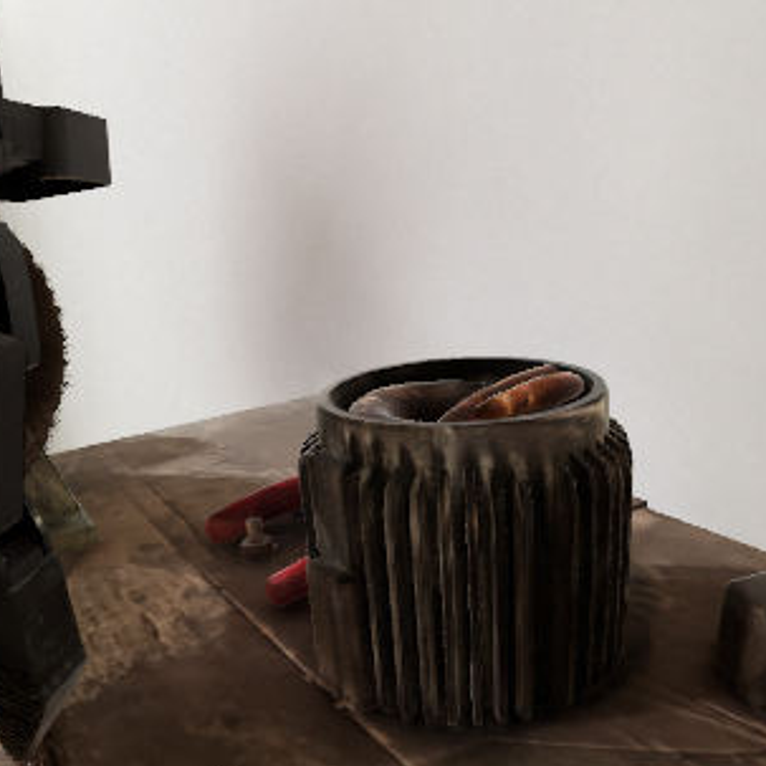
The real-world width of the grey finned motor stator is close to 13.2 cm.
